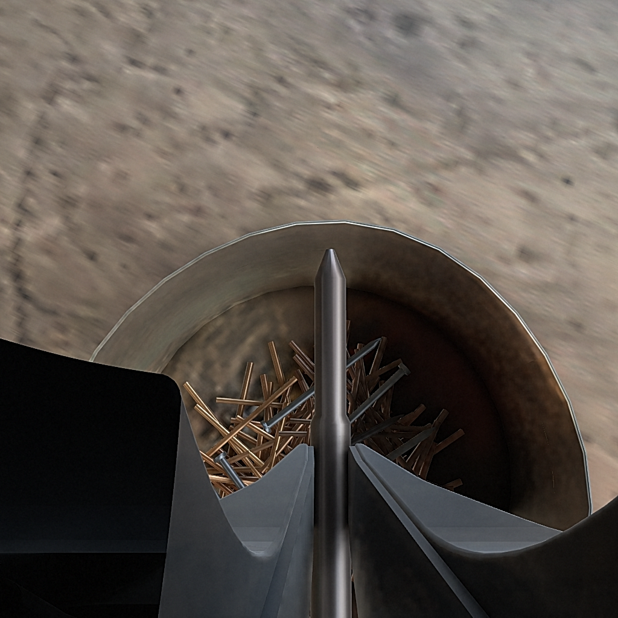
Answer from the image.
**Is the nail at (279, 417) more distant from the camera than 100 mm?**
yep

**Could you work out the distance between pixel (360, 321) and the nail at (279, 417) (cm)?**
3.7

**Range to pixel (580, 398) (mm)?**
185

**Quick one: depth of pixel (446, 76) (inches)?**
8.2

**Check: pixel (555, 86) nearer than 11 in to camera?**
yep

